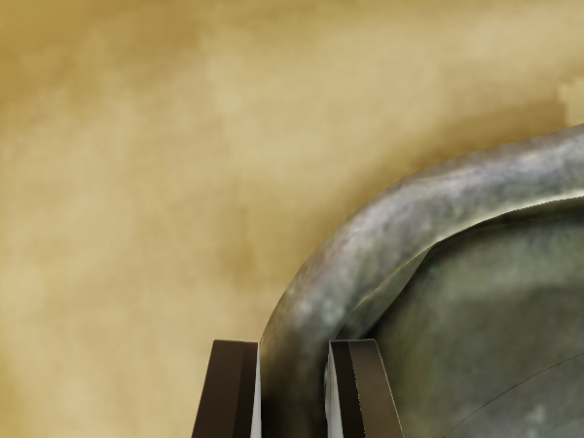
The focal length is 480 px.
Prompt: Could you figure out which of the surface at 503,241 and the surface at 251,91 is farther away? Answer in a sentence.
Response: Between the surface at 251,91 and the surface at 503,241, the one that lies farther from the camera is the surface at 251,91.

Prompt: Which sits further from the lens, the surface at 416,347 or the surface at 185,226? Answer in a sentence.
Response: In this photo, of the surface at 185,226 and the surface at 416,347, the more distant one is the surface at 185,226.

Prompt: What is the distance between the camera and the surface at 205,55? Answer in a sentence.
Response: The surface at 205,55 appears at a camera distance of 137 mm.

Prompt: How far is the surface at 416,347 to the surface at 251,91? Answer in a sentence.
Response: Measured point to point, the surface at 416,347 and the surface at 251,91 are 88 mm apart.

